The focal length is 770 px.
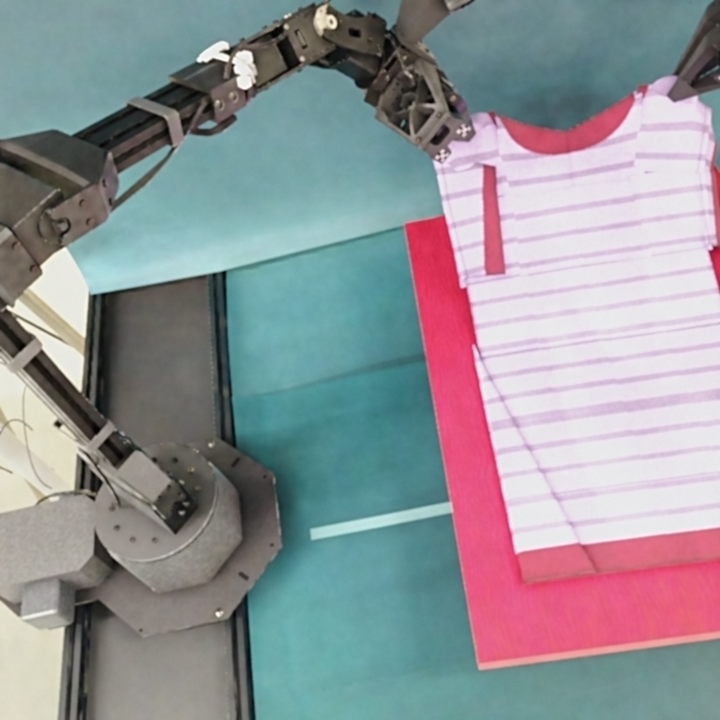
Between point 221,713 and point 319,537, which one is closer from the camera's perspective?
point 221,713

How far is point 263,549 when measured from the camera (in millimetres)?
775

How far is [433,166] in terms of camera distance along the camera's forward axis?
0.986 m

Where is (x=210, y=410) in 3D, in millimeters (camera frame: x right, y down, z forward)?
(-180, 60, 928)

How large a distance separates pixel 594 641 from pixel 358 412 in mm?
366

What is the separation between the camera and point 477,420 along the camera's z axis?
76.3 cm

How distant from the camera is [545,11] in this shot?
84.5cm

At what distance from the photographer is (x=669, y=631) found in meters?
0.625

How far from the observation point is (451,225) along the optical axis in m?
0.824

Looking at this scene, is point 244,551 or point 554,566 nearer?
point 554,566

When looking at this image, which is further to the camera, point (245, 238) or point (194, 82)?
point (245, 238)

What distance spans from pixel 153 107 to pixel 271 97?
353 mm

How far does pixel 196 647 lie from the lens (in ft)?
2.521

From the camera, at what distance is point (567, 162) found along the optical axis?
0.814 metres

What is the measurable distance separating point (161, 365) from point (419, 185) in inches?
15.95

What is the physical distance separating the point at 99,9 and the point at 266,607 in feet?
2.026

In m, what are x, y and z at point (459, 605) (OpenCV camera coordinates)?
(0.097, 0.238, 0.747)

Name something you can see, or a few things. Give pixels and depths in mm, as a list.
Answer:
- board (504, 632): 647 mm
